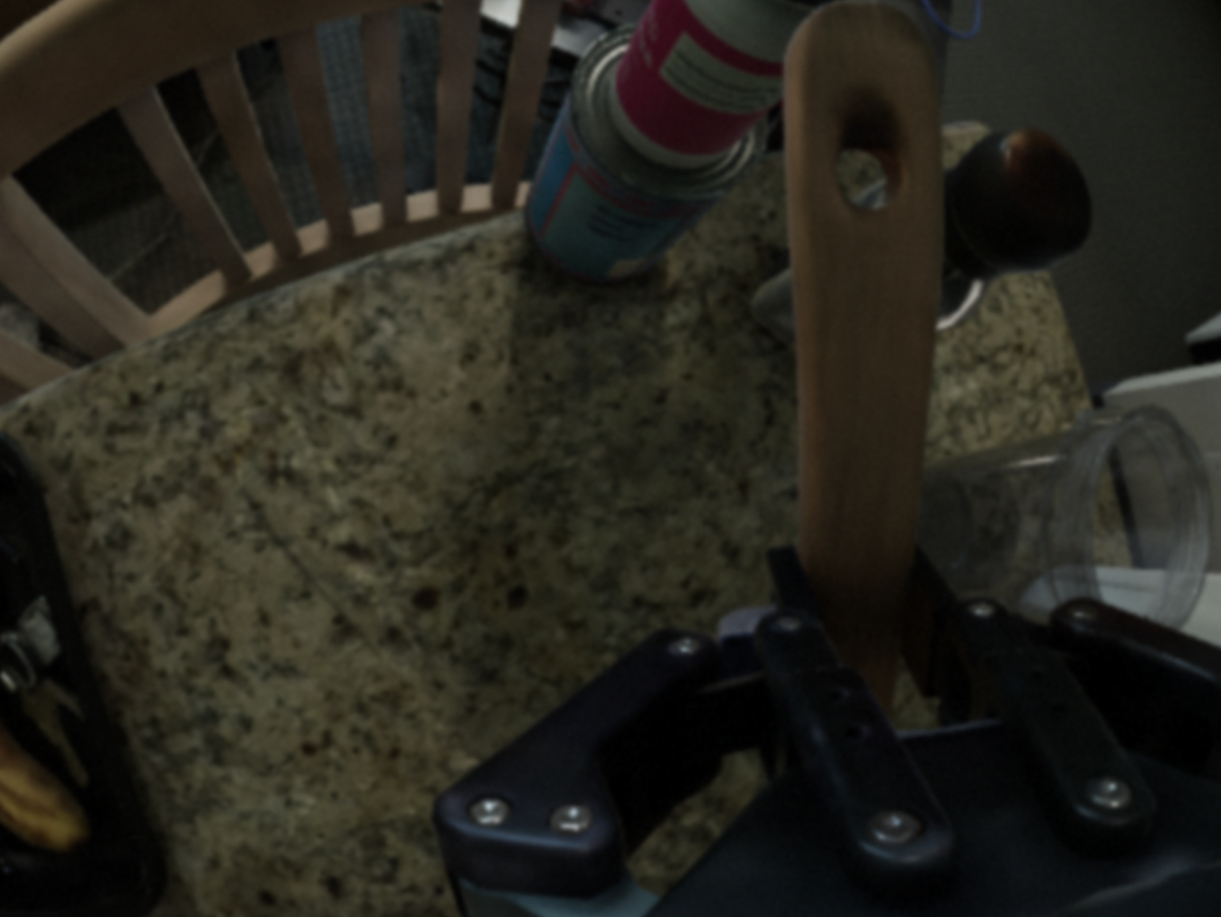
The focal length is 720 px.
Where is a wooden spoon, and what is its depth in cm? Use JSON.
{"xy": [872, 267], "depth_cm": 13.1}
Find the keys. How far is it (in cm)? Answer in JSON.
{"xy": [28, 647], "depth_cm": 21.6}
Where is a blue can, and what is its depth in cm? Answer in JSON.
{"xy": [584, 196], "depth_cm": 25.6}
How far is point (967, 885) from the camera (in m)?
0.062
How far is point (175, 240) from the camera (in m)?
1.053
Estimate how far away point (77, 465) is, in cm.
24.2
